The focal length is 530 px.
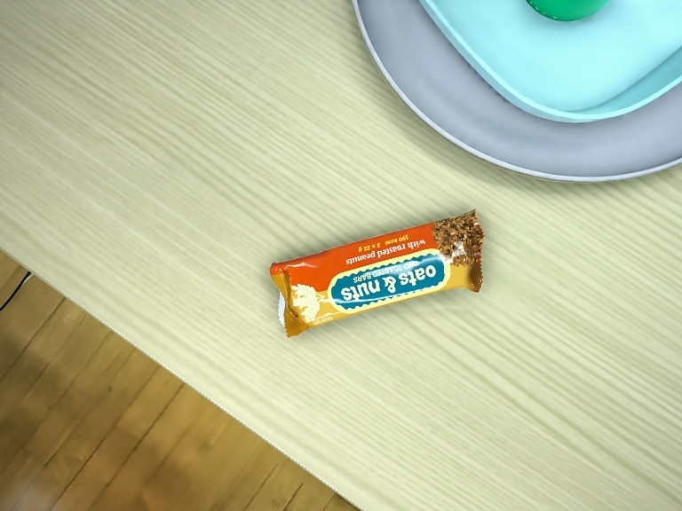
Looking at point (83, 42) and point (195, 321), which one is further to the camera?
point (83, 42)

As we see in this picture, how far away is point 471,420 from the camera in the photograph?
0.292 m

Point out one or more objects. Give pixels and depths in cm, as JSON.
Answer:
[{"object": "orange snack bar", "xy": [377, 269], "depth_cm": 27.8}]

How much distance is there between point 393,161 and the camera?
30.9 centimetres

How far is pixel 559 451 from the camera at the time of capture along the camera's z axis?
289 millimetres

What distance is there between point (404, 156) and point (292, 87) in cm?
7.9

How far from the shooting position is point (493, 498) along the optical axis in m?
0.287

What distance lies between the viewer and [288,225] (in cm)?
30.6

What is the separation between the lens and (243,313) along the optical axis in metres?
0.300

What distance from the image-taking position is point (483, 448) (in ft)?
0.951

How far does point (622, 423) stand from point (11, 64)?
0.414 meters

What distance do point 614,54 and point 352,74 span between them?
6.02 inches

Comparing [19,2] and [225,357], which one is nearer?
[225,357]

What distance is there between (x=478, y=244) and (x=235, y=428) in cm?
81.3

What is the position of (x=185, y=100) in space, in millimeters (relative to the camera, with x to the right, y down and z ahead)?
(-93, -93, 315)

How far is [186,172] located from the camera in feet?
1.018

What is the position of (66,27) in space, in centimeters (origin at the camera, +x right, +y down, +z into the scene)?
(-16.8, -13.9, 32.2)

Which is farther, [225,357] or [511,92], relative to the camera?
[225,357]
